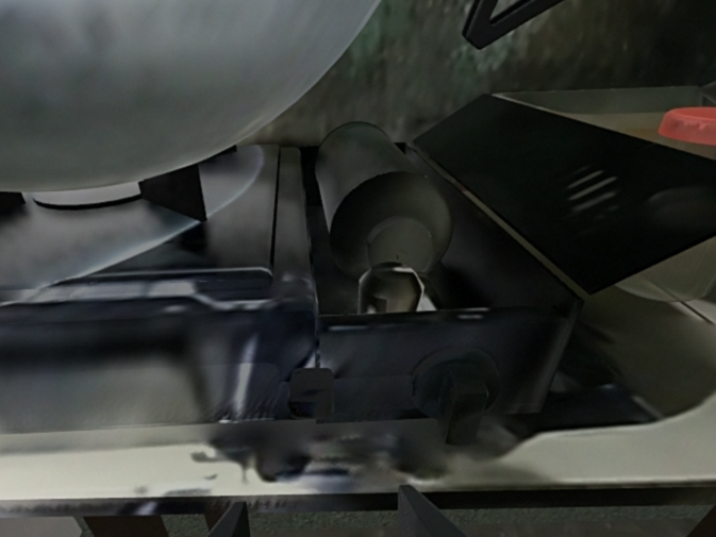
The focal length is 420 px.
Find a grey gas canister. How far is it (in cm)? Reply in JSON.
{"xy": [399, 223], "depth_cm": 20.0}
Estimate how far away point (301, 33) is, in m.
0.137
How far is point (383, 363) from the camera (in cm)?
15.2
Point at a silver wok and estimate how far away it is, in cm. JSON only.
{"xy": [86, 107], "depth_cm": 12.0}
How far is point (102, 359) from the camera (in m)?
0.146
